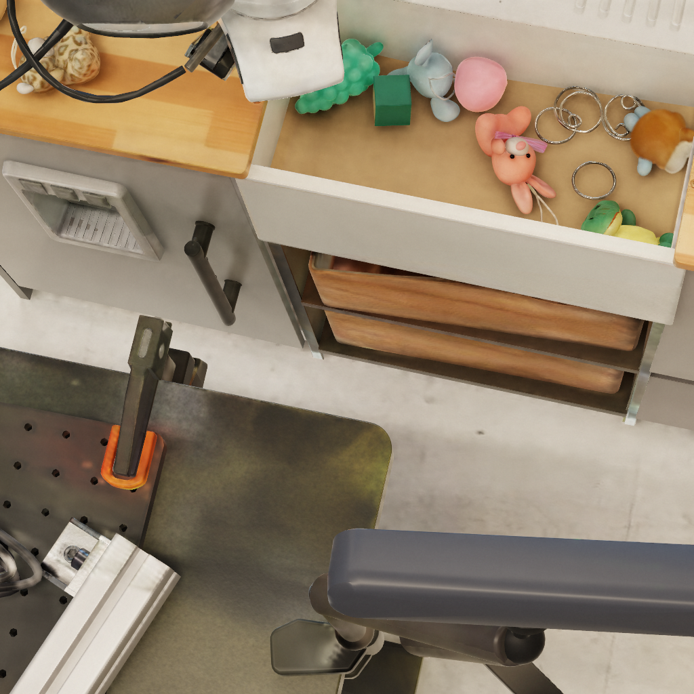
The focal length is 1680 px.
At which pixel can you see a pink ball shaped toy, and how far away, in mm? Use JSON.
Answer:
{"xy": [472, 72], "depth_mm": 1338}

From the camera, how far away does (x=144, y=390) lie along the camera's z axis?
104.3cm

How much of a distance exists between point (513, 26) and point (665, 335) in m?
0.309

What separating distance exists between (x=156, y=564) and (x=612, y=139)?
1.836 feet

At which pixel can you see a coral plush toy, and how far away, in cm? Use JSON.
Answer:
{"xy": [519, 160], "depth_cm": 131.0}

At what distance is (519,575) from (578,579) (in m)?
0.025

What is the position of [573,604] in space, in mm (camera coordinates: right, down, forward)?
(96, 109, 714)

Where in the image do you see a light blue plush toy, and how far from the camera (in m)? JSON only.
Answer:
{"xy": [436, 77], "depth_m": 1.349}

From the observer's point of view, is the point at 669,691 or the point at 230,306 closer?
the point at 230,306

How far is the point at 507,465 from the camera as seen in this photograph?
1.763 m

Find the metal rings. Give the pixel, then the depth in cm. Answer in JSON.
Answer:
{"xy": [565, 125], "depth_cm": 134.8}

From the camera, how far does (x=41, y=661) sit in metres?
0.985

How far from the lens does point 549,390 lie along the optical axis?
1.729m

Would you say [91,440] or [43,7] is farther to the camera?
[43,7]

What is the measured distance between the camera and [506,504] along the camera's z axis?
5.747ft

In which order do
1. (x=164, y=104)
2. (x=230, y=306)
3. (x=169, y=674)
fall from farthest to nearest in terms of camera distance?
(x=230, y=306), (x=164, y=104), (x=169, y=674)

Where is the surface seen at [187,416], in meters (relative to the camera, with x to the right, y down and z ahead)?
(-0.102, 0.044, 1.075)

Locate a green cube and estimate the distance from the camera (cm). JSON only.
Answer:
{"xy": [387, 99], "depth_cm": 134.2}

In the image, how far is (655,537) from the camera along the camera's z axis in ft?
5.673

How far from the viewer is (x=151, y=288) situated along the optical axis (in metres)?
1.680

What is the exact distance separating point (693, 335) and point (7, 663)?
0.662 m

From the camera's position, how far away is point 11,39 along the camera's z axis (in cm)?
130.8
